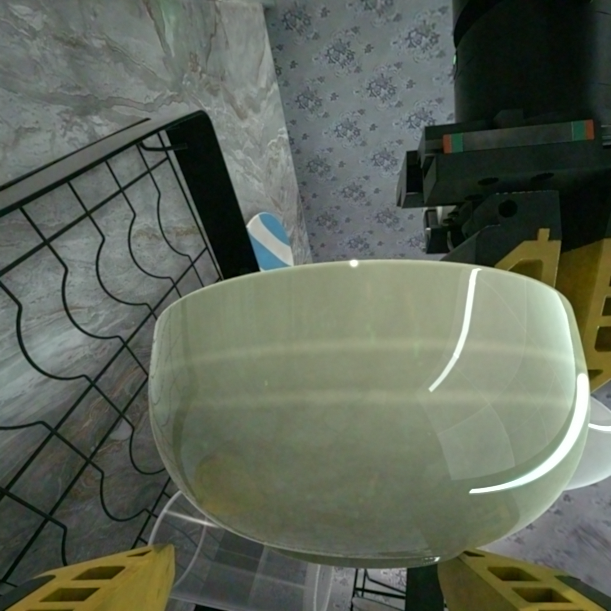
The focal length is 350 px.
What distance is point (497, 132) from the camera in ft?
0.36

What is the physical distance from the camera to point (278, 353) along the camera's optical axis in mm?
76

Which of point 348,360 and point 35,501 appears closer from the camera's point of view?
point 348,360

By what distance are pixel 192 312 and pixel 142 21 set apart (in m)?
0.35

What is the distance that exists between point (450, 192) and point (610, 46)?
66mm

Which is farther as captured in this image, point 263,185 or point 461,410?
point 263,185

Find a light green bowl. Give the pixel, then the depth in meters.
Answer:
(350, 435), 0.070 meters

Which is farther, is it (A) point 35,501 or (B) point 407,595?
(A) point 35,501

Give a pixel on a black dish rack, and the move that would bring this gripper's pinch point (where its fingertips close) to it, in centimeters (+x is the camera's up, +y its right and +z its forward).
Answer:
[214,175], offset (20.0, -7.9, 18.4)

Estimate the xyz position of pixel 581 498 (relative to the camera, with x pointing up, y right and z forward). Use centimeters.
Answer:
(-32.1, 45.8, 58.6)

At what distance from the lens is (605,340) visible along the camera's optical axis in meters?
0.13

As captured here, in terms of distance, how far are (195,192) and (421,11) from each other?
18.67 inches

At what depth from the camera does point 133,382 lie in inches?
11.99

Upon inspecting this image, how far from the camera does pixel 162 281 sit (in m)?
0.33

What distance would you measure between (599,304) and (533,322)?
57mm

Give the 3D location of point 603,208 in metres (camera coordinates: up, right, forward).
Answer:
(0.030, 0.093, 0.110)

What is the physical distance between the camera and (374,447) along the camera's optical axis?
0.07m

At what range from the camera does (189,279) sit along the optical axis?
37.2 cm

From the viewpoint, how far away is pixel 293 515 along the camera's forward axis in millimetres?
77
